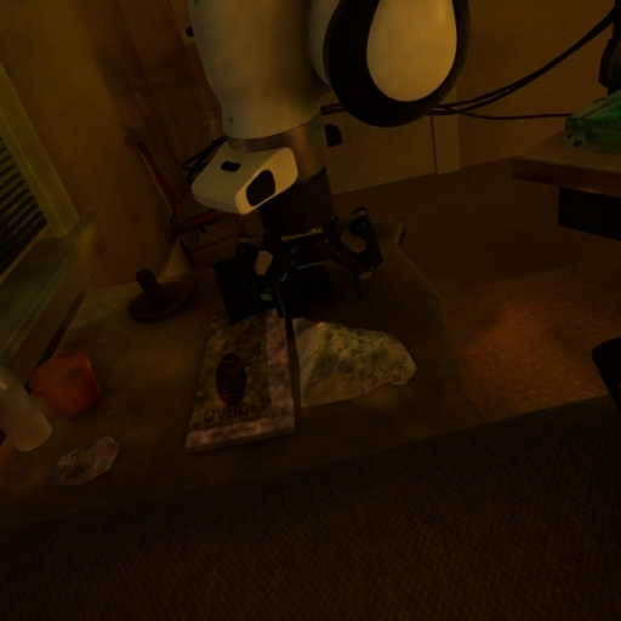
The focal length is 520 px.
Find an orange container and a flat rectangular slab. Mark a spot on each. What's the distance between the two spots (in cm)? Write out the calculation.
Orange container: pixel (64, 389), depth ≈ 60.9 cm
Flat rectangular slab: pixel (228, 382), depth ≈ 61.0 cm
Gap across the image ≈ 19.3 cm
Depth gap = 61.0 - 60.9 = 0.1 cm
Distance = sqrt(gap across the image^2 + depth gap^2) = sqrt(19.3^2 + 0.1^2) = 19.3 cm
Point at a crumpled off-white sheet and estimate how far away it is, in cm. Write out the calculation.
Pixel: (346, 366)
Edge pixels: (299, 362), (406, 350)
Apparent size = sqrt((406 - 299)^2 + (362 - 350)^2) = 108 px
Real size ≈ 12.6 cm
Distance from the camera = focal length * real size / apparent size = 520 * 12.6 / 108 = 60.7 cm
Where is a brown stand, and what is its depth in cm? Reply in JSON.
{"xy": [148, 300], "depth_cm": 79.3}
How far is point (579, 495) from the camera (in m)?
0.279
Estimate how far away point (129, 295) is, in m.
0.864
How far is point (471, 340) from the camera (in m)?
1.484
